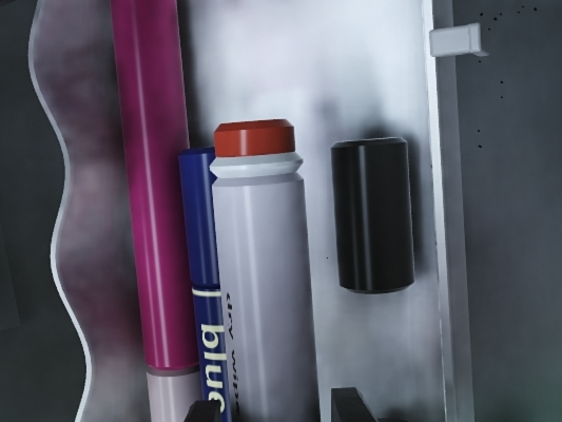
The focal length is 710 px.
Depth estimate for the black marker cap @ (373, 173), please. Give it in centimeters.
13.8cm
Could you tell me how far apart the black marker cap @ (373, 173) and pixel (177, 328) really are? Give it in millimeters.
60mm
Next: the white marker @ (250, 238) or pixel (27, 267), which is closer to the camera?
the white marker @ (250, 238)
